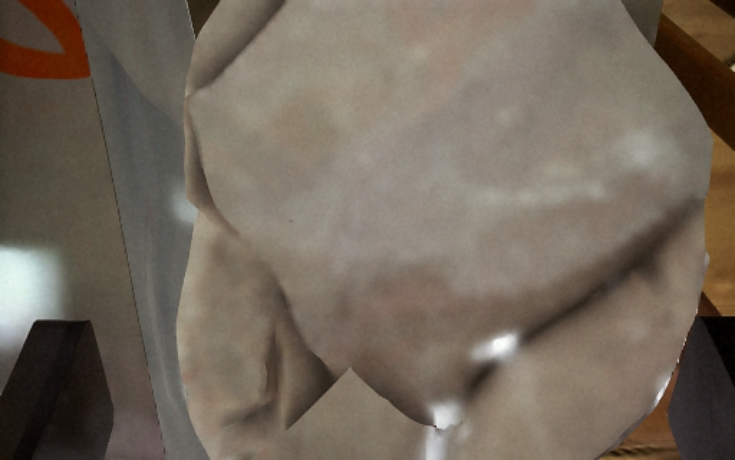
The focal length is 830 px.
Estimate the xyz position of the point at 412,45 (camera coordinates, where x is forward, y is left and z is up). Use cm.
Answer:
(9.3, -0.5, 2.1)

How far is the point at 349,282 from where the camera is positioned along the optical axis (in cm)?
10.8

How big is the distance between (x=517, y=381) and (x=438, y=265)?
0.081 ft

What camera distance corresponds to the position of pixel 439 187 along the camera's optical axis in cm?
9.9

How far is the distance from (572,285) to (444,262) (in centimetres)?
2.1

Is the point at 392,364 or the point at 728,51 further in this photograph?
the point at 728,51

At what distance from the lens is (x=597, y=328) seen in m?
0.117

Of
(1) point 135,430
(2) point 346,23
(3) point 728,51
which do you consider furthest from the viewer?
(3) point 728,51

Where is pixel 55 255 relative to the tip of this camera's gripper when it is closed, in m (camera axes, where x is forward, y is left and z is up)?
(0.015, 0.060, 0.008)

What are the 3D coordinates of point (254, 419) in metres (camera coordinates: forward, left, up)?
(0.141, 0.019, -0.032)

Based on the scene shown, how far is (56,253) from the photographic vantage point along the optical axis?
0.149m

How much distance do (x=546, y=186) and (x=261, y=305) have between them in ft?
0.166

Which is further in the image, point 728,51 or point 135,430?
point 728,51

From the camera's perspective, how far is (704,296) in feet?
1.300

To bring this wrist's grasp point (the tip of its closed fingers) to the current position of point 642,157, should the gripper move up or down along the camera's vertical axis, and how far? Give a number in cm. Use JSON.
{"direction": "up", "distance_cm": 2.1}

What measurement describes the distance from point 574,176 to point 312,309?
0.127ft

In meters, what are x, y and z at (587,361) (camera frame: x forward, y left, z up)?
(0.116, -0.031, -0.018)

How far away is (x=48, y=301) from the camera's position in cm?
15.5

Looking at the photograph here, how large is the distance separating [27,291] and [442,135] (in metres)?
0.095

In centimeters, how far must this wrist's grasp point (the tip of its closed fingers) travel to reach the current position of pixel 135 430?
7.2

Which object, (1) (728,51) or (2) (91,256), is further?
(1) (728,51)

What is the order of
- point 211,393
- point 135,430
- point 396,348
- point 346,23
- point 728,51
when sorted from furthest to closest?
point 728,51 → point 135,430 → point 211,393 → point 396,348 → point 346,23

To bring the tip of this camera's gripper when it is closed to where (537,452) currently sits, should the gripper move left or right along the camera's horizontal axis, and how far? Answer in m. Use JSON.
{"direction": "right", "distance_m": 0.020}

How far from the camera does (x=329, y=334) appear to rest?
11.4cm

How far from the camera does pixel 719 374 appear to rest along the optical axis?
0.109m

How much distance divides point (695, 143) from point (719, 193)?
120.7 cm

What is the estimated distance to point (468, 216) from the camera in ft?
0.334
